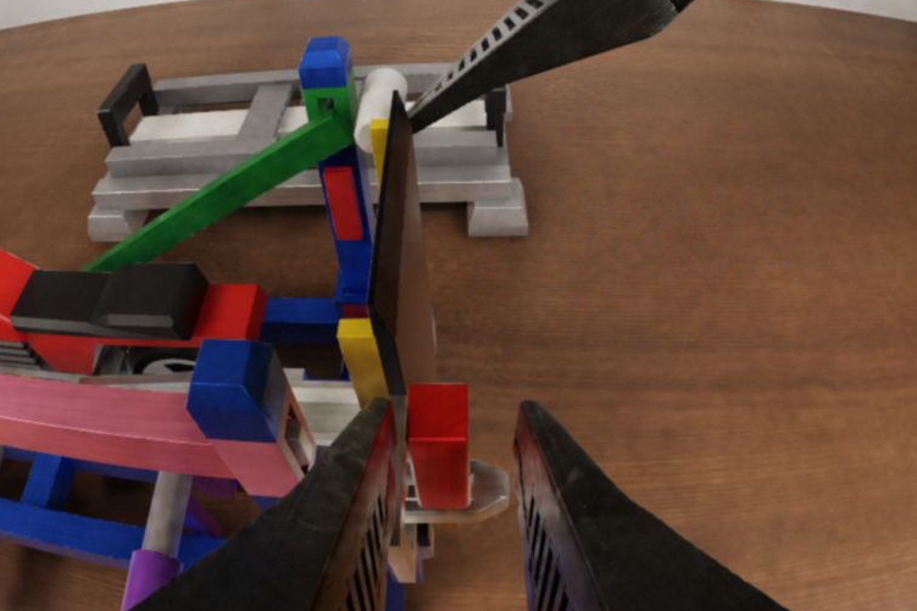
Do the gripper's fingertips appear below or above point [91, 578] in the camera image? above
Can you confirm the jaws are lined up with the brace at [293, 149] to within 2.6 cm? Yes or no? no
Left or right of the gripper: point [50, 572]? left
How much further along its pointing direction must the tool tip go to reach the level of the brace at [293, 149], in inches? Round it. 3 in
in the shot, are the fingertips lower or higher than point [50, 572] higher
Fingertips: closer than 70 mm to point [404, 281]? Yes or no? yes
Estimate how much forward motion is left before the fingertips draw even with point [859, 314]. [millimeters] 133 mm
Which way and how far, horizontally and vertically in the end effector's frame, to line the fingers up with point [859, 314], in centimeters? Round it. right: 19 cm, then down: 7 cm
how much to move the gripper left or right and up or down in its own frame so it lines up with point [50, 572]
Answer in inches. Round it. left: 6 in, then down: 5 in
